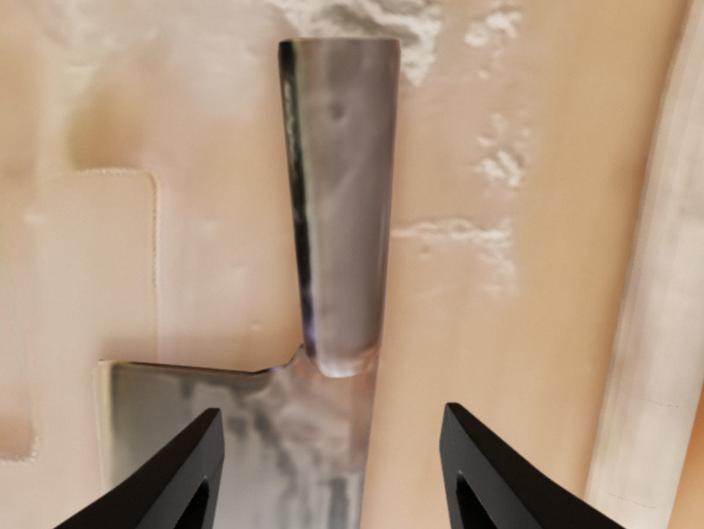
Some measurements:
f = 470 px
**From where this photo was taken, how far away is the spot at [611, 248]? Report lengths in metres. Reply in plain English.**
It's about 0.162 meters away.

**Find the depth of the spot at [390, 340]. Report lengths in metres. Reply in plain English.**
About 0.166 meters.

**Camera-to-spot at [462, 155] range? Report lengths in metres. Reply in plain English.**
It's roughly 0.153 meters from the lens.

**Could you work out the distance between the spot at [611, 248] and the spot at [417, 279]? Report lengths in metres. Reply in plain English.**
Just about 0.065 meters.

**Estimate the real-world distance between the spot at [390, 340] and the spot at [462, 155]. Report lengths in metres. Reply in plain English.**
Close to 0.067 meters.

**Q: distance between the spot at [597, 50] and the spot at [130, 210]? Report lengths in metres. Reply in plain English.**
That's roughly 0.156 meters.

